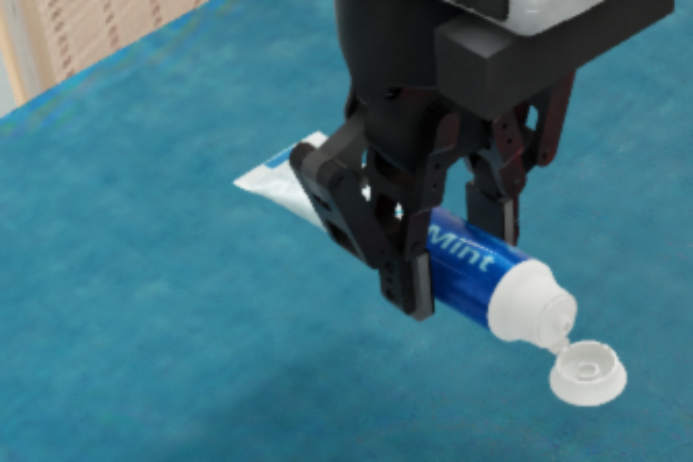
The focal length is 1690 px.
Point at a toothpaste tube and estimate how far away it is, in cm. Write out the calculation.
Location: (476, 257)
Opposite edges: (498, 337), (550, 271)
Apparent span = √((550 − 498)² + (337 − 271)²) = 84 px
True span ≈ 3.4 cm
Distance from the camera = focal length × true span ÷ apparent span = 1690 × 3.4 ÷ 84 = 68.4 cm
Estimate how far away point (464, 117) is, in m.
0.658
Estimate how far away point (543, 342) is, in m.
0.672
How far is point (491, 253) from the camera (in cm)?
68.5
